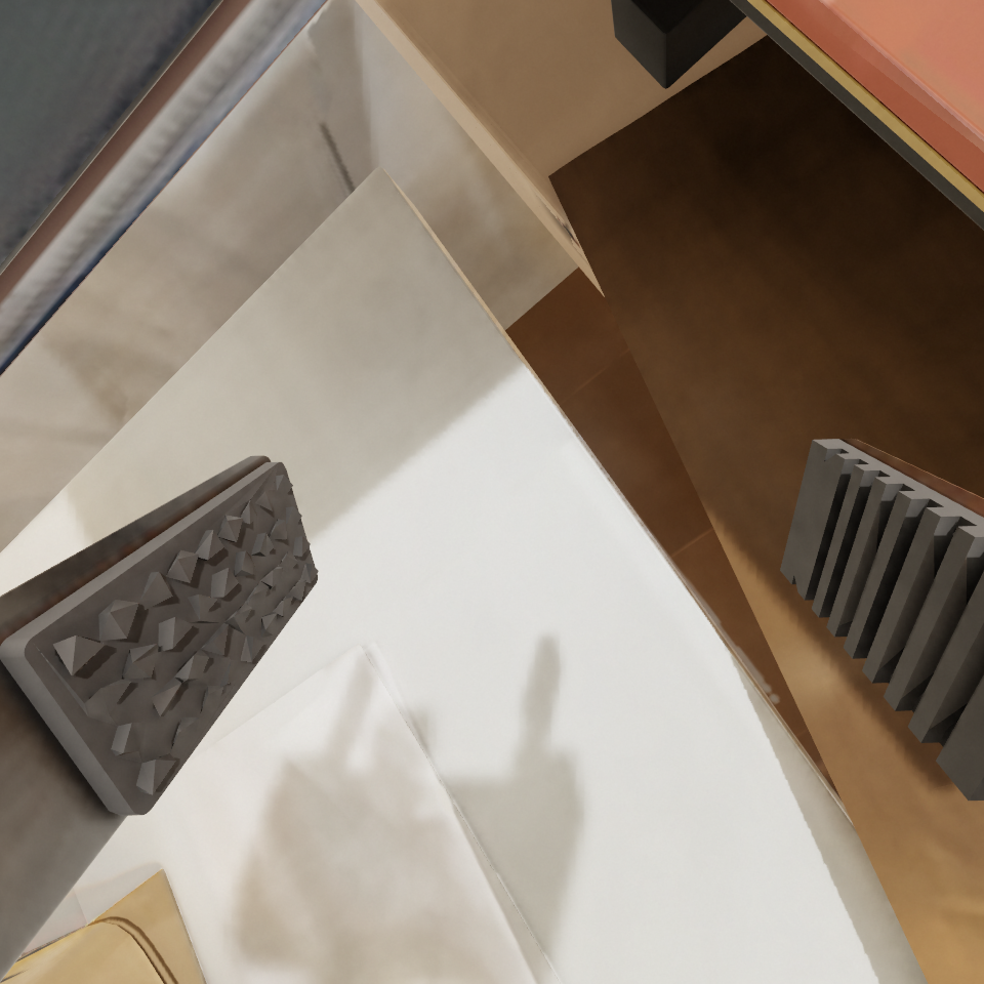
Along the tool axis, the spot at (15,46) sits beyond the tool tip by 2.2 cm.
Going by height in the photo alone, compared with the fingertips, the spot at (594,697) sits lower.
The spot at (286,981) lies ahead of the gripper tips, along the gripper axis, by 4.8 cm.
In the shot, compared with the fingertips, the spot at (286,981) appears lower.
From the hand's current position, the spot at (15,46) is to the left.
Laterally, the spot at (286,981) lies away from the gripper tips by 15.3 cm to the left.
